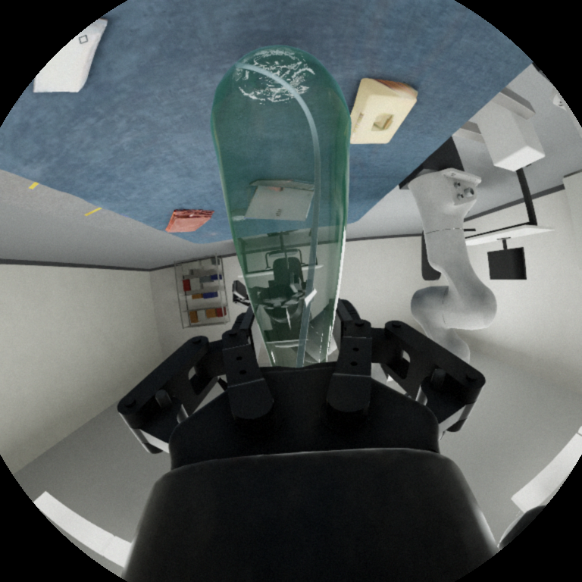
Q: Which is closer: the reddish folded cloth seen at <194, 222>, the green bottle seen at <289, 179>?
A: the green bottle
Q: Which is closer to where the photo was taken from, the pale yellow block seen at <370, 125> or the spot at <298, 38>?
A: the spot at <298, 38>
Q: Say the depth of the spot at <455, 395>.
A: around 6.1 cm
